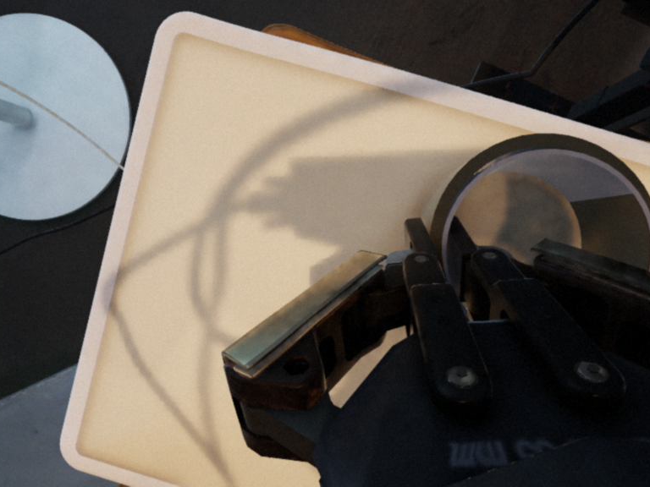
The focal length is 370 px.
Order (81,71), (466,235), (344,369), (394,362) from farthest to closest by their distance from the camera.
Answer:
(81,71)
(466,235)
(344,369)
(394,362)

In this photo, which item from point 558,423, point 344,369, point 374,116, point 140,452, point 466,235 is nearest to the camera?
point 558,423

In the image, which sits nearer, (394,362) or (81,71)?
(394,362)

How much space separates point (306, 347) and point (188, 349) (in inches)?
5.99

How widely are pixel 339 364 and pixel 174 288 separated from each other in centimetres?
13.8

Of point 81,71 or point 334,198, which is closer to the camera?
point 334,198

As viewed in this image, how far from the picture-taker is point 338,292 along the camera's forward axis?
0.346 feet

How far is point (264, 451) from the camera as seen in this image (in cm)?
9.4

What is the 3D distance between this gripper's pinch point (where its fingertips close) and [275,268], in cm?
8.8

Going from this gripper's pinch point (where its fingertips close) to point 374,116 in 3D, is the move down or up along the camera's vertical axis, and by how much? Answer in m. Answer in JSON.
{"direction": "up", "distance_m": 0.065}

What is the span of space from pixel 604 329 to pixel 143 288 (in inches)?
8.59

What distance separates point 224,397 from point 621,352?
19.3 cm

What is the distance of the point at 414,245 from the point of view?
0.141 m

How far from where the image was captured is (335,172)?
202 mm

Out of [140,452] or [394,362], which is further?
[140,452]

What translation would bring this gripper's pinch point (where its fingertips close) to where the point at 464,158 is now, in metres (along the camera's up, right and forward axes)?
(0.042, 0.026, 0.026)

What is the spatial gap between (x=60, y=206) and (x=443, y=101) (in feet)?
4.159

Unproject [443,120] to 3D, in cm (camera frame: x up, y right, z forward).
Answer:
(6.6, 6.4, 19.5)

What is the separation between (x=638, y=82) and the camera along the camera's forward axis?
0.641 metres

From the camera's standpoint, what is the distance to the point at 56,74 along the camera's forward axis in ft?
3.735

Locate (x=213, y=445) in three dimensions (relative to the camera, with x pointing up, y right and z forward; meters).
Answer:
(-0.118, -0.064, 0.223)

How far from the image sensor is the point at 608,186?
144mm

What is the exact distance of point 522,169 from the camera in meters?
0.174

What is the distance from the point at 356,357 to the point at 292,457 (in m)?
0.036

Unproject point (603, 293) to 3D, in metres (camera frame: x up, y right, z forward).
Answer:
(-0.014, 0.080, 0.101)

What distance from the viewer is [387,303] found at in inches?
4.78

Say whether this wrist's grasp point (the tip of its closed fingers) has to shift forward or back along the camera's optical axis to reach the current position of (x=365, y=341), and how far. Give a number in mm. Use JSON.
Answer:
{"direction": "back", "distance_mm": 44}
